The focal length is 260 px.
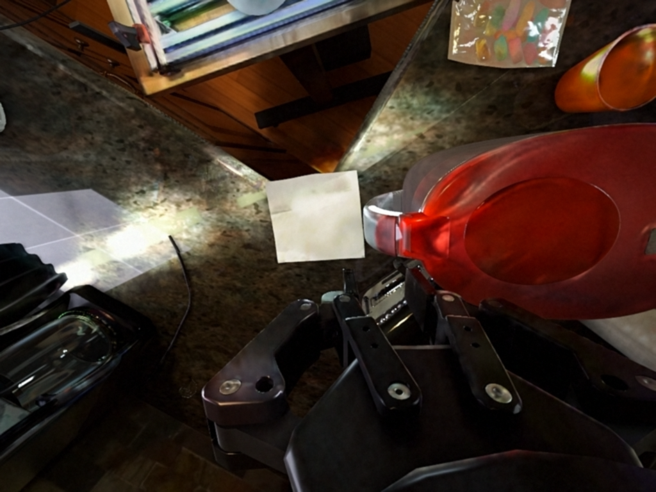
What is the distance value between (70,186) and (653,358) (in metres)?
0.896

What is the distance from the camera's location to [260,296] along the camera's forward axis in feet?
1.731

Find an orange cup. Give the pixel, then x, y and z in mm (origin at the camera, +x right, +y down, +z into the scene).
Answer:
[631,75], at (372, -208, 319)

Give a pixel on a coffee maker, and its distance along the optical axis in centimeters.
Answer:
(38,446), 41.5 centimeters

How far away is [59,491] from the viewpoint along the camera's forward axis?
480mm

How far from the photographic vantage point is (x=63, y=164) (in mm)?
494

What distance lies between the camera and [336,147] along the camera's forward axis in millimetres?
1286

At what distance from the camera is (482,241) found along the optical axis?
0.616 feet

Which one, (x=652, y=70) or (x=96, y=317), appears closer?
(x=652, y=70)

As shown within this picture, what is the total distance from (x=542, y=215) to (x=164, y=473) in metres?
0.826

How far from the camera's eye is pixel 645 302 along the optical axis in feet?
0.604

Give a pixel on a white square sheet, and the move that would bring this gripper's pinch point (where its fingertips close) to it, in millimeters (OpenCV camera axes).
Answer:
(312, 216), offset (-60, -76, 293)

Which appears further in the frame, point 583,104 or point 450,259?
point 583,104

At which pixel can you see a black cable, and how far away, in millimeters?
[189, 286], 535 millimeters

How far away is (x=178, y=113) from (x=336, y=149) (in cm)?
77.5

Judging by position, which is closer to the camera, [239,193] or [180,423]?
[239,193]

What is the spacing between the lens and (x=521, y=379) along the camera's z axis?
0.263 feet

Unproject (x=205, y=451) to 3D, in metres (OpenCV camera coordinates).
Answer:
(-0.303, 0.507, 0.645)

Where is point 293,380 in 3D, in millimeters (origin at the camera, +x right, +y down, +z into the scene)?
(-14, 55, 106)

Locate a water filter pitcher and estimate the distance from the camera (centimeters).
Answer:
(387, 218), 20.9 centimeters

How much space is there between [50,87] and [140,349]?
523 millimetres

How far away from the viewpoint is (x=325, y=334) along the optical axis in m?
0.118
